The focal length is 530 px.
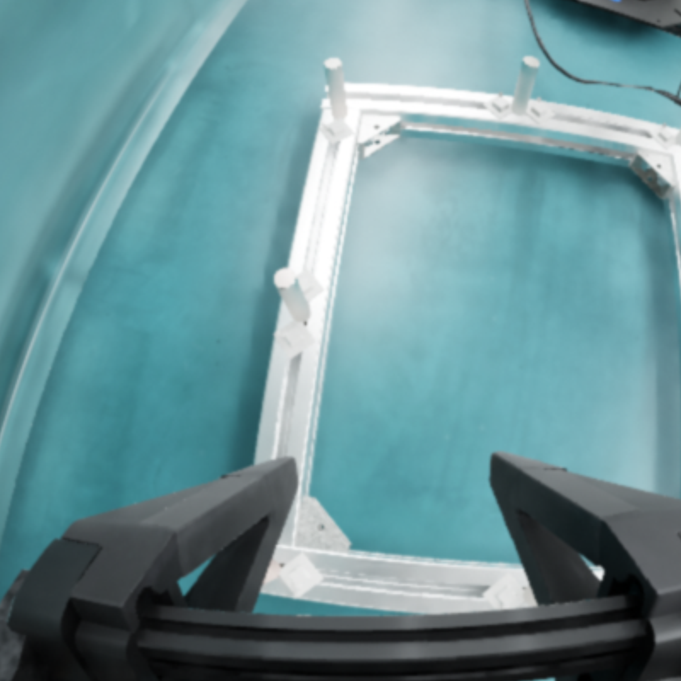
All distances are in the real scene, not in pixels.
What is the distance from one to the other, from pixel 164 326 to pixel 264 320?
0.074 metres

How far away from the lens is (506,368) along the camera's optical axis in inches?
12.75

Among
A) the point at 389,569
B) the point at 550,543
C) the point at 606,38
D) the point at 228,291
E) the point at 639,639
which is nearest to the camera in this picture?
the point at 639,639

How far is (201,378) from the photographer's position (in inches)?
13.54

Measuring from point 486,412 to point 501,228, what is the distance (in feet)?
0.435

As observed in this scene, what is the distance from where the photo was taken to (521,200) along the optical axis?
0.362 metres

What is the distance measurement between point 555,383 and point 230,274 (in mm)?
233

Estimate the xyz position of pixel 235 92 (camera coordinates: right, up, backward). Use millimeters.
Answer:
(-95, 218, -424)

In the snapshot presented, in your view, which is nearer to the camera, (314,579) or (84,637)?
(84,637)

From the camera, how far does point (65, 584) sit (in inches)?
3.02

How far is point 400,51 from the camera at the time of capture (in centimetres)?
42.2

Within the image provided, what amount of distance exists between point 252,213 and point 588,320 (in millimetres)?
251

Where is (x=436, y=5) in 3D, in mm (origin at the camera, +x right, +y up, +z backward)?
(87, 331, -441)

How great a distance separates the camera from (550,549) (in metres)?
0.124

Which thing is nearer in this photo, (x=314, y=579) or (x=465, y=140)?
(x=314, y=579)

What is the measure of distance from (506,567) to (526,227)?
231 millimetres

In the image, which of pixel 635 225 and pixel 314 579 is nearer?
pixel 314 579

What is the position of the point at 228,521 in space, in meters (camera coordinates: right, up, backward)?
(-0.026, -0.041, -0.114)

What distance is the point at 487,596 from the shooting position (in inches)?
9.98

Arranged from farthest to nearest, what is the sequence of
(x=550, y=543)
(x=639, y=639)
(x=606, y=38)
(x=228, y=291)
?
1. (x=606, y=38)
2. (x=228, y=291)
3. (x=550, y=543)
4. (x=639, y=639)

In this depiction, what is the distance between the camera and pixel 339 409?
0.327 m

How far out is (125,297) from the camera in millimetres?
371

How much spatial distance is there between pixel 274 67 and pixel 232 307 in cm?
23.4
